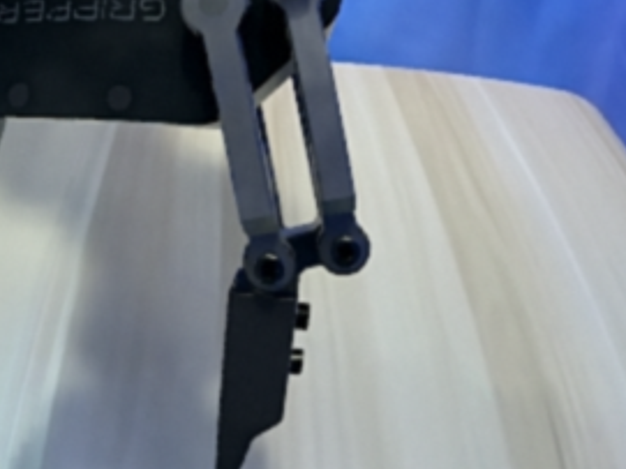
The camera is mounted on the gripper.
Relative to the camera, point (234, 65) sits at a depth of 3.2 in.
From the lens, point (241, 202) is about 3.4 in away.
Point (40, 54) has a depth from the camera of 3.4 in.
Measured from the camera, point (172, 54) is 3.4 in away.
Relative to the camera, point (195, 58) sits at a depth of 3.4 in.
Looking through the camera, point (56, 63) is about 3.4 in away.
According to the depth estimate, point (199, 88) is 3.5 in from the camera.
